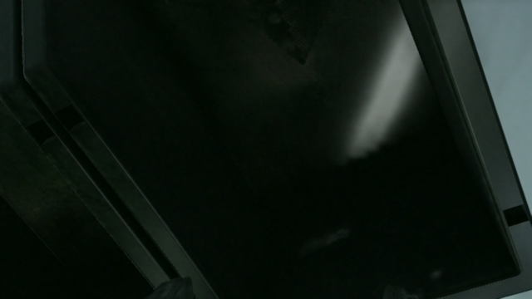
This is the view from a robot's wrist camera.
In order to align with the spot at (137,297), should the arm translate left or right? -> Left for the spot at (137,297).
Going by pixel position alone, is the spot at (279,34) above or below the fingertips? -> In the picture, the spot at (279,34) is above the fingertips.
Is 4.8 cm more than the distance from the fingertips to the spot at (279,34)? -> No
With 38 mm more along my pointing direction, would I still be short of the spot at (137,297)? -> Yes
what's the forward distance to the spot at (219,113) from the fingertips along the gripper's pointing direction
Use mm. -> Around 108 mm to go.
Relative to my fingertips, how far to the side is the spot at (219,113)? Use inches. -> Approximately 1.3 in to the left.
